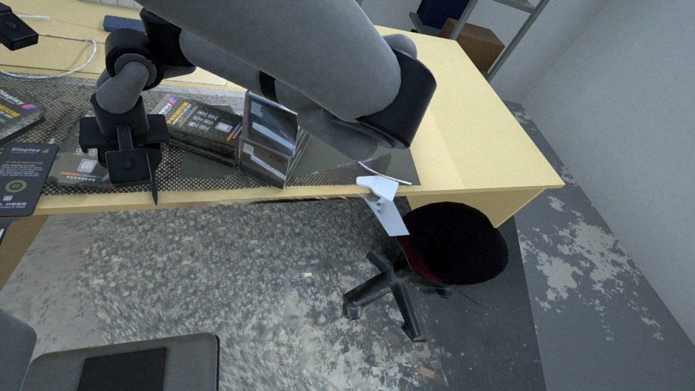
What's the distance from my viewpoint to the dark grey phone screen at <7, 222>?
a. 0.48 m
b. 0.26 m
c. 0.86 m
a. 0.48 m

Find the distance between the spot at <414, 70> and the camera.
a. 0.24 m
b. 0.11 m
a. 0.24 m

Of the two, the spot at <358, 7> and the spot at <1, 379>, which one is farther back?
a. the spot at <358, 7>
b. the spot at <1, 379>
b. the spot at <1, 379>

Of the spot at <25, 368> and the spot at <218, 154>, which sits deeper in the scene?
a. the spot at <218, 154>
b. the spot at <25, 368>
a. the spot at <218, 154>

